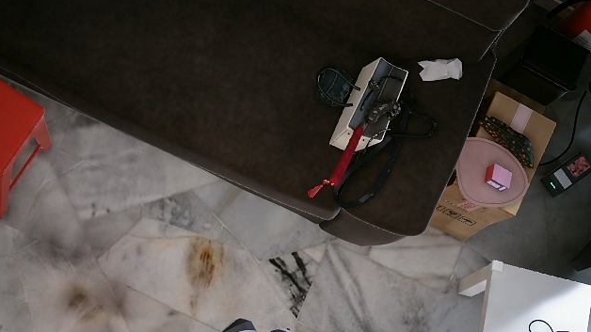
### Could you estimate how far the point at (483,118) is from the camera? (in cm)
468

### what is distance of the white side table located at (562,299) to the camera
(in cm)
473

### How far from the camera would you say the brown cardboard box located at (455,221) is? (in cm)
496

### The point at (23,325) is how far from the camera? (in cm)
469

